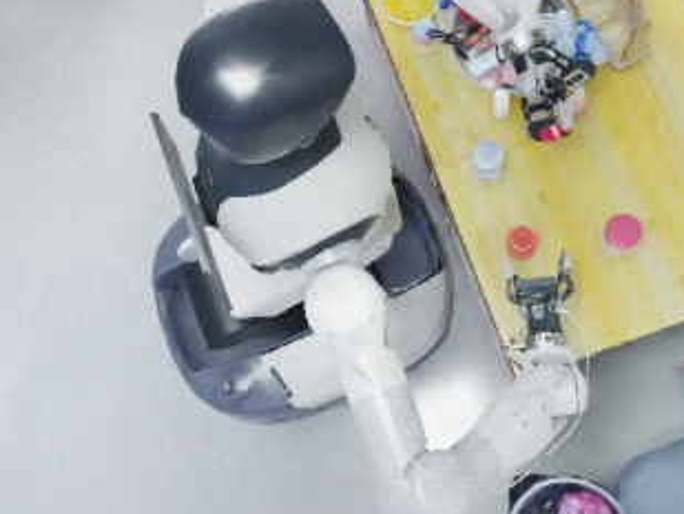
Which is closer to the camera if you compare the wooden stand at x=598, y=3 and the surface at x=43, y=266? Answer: The wooden stand at x=598, y=3.
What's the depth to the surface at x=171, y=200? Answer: ~250 cm.
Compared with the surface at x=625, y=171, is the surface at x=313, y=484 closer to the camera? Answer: Nope.
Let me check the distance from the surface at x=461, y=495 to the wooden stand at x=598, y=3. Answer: ~107 cm.
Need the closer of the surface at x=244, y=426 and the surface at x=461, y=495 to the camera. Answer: The surface at x=461, y=495.
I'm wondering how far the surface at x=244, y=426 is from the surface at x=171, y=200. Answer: ~70 cm.
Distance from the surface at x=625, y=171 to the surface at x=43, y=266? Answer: ~171 cm.
